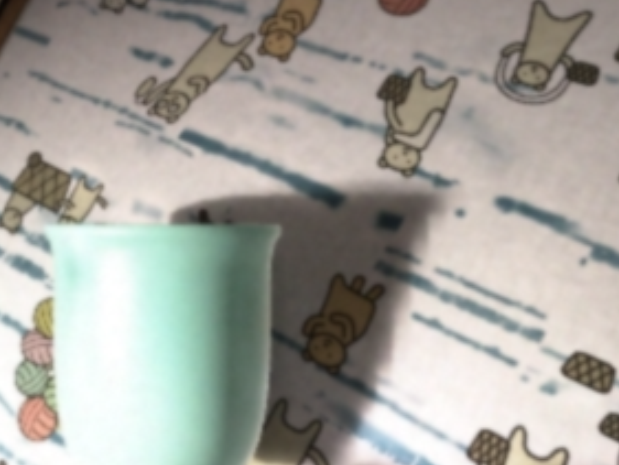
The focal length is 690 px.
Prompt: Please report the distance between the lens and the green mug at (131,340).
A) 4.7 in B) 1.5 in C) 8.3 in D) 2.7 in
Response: C) 8.3 in

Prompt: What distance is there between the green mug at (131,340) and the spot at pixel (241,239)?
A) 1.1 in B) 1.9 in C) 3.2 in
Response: B) 1.9 in

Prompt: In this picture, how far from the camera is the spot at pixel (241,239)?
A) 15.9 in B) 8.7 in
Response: B) 8.7 in

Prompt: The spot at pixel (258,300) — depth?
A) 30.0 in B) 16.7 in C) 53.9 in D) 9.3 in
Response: D) 9.3 in

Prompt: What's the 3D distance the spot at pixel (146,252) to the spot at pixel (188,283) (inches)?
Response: 0.6 in

